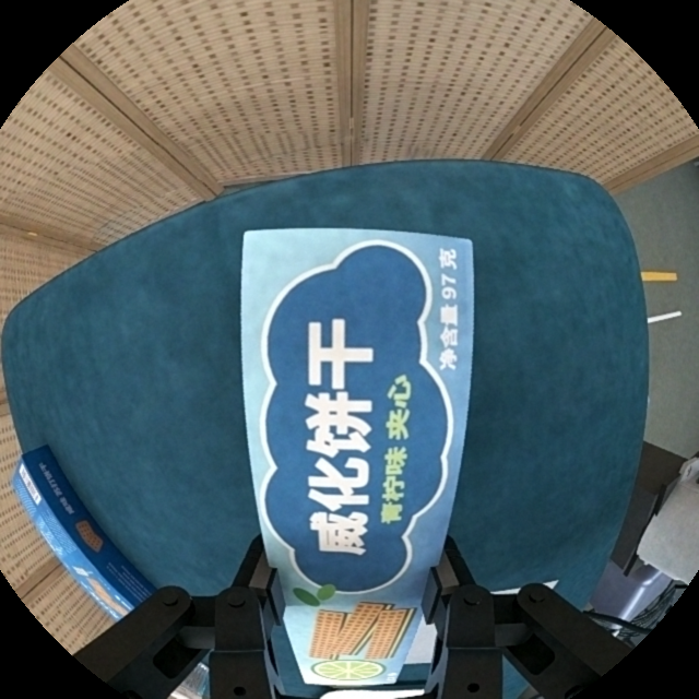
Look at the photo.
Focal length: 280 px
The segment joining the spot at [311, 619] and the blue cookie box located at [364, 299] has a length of 10.9 cm.
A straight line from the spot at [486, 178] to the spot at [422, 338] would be 15.9 cm long.
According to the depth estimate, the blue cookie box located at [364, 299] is 6.2 cm from the camera.
